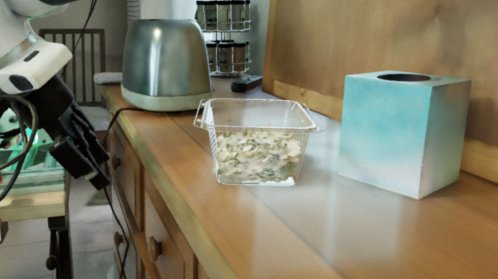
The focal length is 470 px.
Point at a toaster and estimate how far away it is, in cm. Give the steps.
Location: (157, 82)
Edge pixels: (166, 19), (166, 112)
Span in the image = 112 - 19 = 93 px
Real span ≈ 18.4 cm
Distance from the camera = focal length × real span / span in the image = 470 × 18.4 / 93 = 93.0 cm
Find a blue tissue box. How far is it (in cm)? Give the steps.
Location: (404, 142)
Edge pixels: (340, 127), (463, 141)
Span in the image = √((463 - 340)² + (141 - 127)²) = 124 px
Real span ≈ 14.9 cm
Distance from the camera = focal length × real span / span in the image = 470 × 14.9 / 124 = 56.5 cm
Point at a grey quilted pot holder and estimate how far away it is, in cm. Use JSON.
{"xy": [110, 78], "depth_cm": 136.7}
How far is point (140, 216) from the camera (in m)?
1.01
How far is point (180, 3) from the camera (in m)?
2.51
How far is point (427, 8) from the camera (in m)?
0.70
